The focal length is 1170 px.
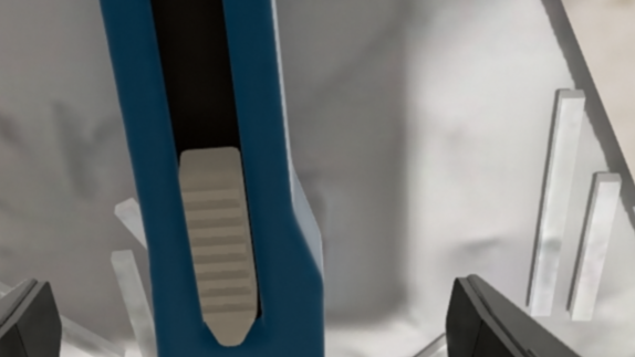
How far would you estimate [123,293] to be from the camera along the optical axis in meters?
0.186

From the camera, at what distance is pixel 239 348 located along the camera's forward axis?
174mm

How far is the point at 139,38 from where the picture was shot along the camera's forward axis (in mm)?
140

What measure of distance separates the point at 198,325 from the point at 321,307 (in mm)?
18

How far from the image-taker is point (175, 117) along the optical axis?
15.2cm

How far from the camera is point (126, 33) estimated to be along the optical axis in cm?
13.9

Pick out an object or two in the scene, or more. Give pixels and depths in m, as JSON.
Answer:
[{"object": "thin white strip", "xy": [596, 256], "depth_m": 0.182}]

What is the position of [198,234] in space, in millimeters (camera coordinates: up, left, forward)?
(-8, 16, 157)

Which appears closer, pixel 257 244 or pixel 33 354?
pixel 33 354

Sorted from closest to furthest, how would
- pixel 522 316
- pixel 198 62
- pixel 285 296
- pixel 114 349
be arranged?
pixel 522 316, pixel 198 62, pixel 285 296, pixel 114 349

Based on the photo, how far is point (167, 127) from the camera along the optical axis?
0.491 ft

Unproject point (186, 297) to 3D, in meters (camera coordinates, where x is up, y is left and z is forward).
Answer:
(-0.017, 0.019, 0.167)

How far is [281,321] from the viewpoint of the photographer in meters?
0.171

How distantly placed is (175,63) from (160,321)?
1.68 inches

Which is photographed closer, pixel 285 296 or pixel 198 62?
pixel 198 62

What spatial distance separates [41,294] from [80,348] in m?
0.056

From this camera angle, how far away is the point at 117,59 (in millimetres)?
142
